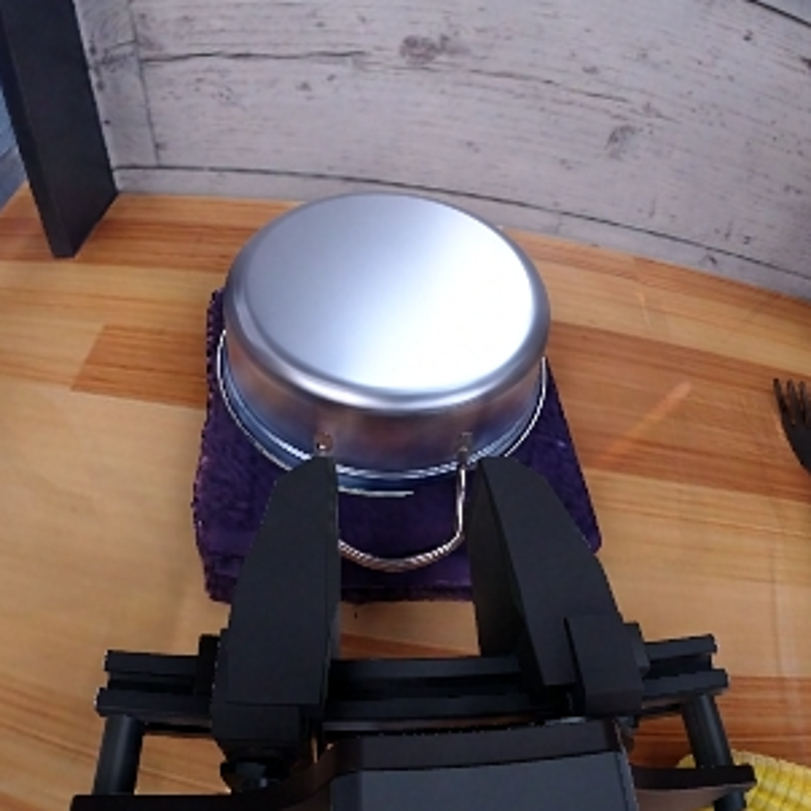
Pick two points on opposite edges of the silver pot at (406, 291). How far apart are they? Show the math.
Real size ≈ 8.8 cm
Edges: (229, 268), (513, 450)
Apparent size = √((513 - 229)² + (450 - 268)²) = 337 px
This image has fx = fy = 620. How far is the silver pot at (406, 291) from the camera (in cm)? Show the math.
Depth = focal length × real size / apparent size = 620 × 8.8 / 337 = 16.2 cm
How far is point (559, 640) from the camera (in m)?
0.083
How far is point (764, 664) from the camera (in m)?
0.137
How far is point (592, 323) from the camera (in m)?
0.204
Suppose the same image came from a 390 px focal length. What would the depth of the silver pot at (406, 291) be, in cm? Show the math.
Depth = focal length × real size / apparent size = 390 × 8.8 / 337 = 10.2 cm
